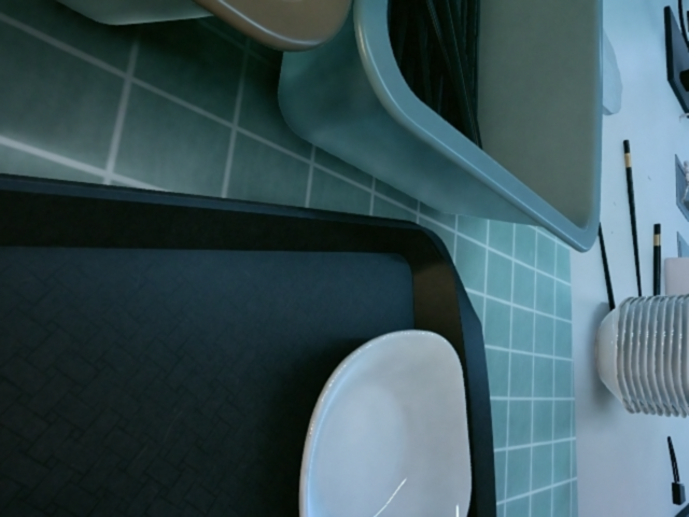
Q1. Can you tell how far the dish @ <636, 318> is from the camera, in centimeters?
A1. approx. 51.1 cm

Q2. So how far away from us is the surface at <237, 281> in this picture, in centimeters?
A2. approx. 20.5 cm

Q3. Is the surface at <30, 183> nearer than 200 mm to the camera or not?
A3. yes

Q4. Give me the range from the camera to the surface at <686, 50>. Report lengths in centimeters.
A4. approx. 110.2 cm

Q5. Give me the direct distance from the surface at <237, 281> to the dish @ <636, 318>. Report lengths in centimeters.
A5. approx. 47.9 cm

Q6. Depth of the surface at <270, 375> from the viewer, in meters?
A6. approx. 0.214 m

